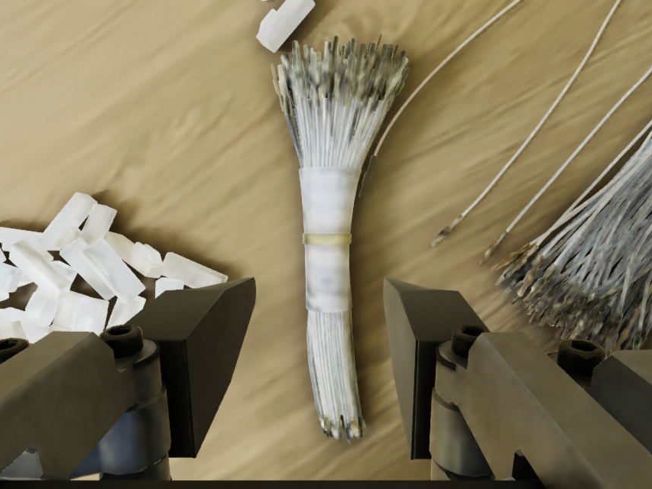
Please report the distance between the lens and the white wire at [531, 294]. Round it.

18 centimetres

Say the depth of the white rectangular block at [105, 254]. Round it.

18 centimetres

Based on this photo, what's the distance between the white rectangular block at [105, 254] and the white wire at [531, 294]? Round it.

16 centimetres

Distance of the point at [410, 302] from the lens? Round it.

9 centimetres

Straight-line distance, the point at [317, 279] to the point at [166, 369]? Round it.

11 centimetres

